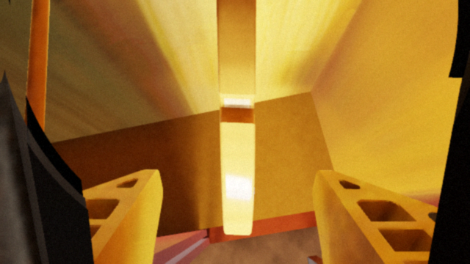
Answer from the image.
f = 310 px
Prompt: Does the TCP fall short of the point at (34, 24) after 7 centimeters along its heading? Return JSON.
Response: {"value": true}

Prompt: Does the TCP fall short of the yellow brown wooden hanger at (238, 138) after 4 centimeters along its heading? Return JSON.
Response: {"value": false}

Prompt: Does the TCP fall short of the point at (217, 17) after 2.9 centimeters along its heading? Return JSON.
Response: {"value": true}

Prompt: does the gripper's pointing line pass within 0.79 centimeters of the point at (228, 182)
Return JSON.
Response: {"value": false}

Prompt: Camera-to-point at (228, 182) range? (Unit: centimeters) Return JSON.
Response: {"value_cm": 13.1}

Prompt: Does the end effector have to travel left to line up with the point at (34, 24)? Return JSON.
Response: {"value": true}

